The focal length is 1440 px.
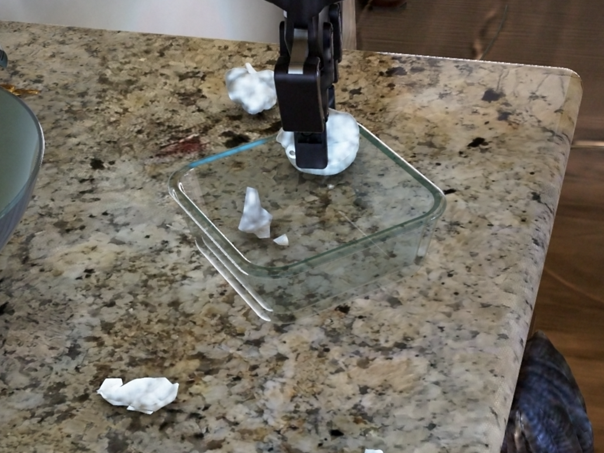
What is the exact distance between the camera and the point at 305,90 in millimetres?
910

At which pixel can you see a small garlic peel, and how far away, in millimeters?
[248,223], 1096 millimeters

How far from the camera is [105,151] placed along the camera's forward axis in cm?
121.2

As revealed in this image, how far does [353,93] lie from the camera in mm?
1271

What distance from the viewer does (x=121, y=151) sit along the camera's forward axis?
121.1cm

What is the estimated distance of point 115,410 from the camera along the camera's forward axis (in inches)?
37.15

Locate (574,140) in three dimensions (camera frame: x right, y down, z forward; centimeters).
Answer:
(55.1, -17.4, 290.6)

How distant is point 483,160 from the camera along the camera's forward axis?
116.9cm

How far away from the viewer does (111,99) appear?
1285 millimetres

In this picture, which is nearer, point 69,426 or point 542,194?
point 69,426

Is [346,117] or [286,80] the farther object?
[346,117]

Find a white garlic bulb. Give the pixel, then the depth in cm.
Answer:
[256, 97], 122.8 cm

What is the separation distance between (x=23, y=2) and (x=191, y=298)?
742 mm

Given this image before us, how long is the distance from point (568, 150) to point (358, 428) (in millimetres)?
388

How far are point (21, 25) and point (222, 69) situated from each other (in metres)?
0.230

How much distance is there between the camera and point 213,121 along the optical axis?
124.3 cm

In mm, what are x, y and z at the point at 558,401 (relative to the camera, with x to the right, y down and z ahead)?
(197, 134, 1104)

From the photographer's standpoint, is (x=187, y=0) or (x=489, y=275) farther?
(x=187, y=0)

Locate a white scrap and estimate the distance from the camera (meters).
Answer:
(146, 394), 0.945 meters

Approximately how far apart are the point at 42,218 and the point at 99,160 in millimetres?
90
